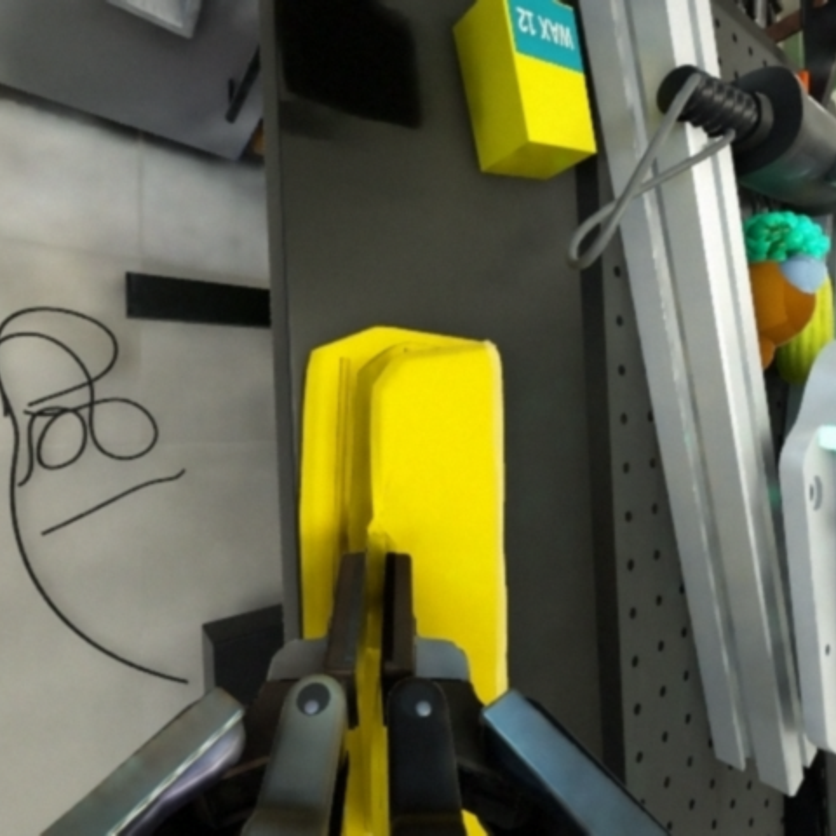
Q1. To center the gripper on the yellow box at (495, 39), go left or right? Format: JSON
A1. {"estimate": "right"}

Q2. By how much should the gripper move forward to bring its tips level with the yellow box? In cm, please. Roughly is fine. Format: JSON
A2. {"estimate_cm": 13}

